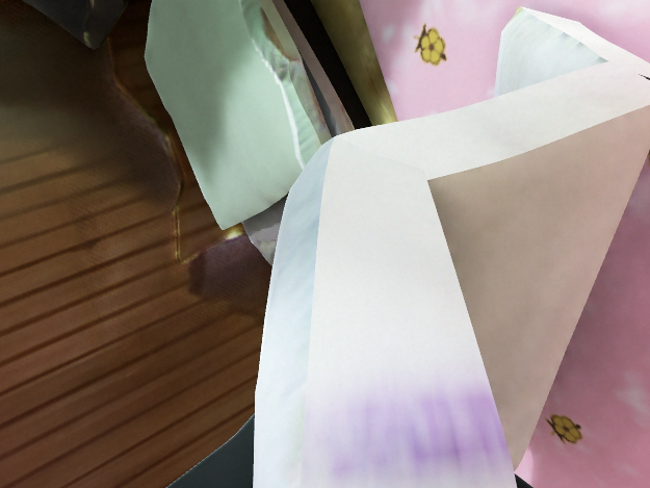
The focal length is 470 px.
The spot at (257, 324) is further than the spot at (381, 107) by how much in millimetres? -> roughly 176 mm
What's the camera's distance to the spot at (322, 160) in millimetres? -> roughly 101 mm
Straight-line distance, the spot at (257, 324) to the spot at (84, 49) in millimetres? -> roughly 341 mm
